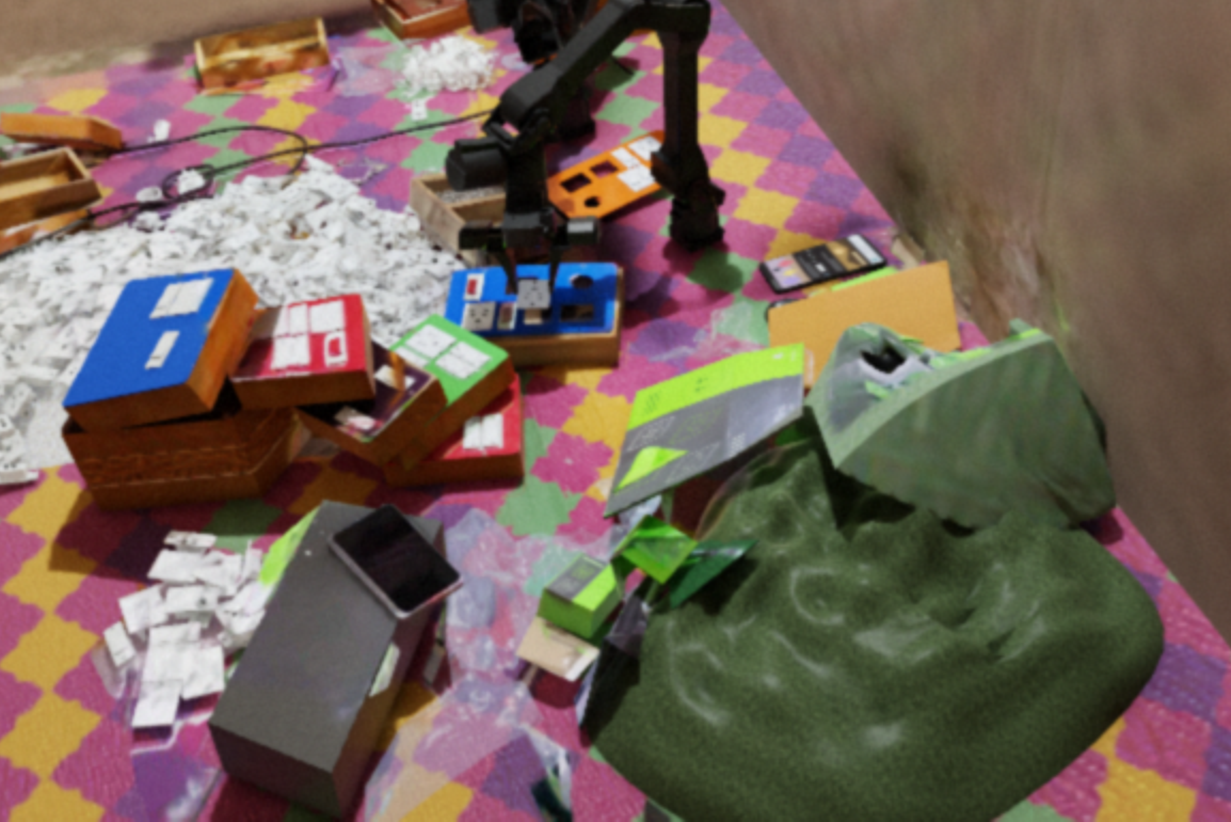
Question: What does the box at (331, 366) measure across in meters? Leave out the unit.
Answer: 0.16

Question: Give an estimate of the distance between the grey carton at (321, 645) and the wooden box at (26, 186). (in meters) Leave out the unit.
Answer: 1.21

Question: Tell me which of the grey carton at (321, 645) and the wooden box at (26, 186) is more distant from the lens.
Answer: wooden box

